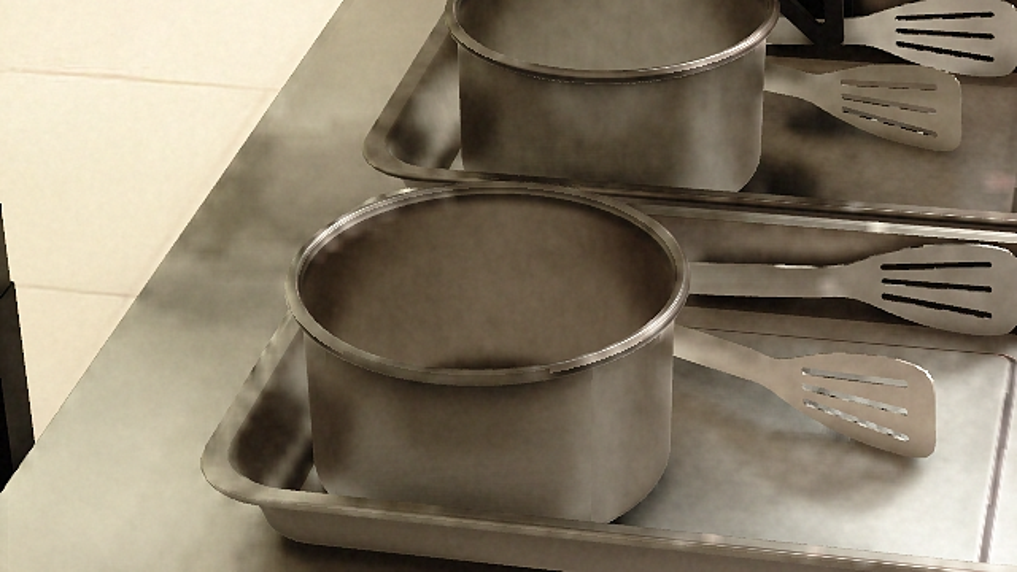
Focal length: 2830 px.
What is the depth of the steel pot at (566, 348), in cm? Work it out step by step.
Real size ≈ 16.1 cm
Edges: (298, 324), (671, 363)
Size in pixels = √((671 − 298)² + (363 − 324)²) = 375 px
Distance from the camera = focal length × real size / size in pixels = 2830 × 16.1 / 375 = 121.5 cm
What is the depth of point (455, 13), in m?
1.486
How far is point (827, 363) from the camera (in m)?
1.270
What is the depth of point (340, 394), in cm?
120.5
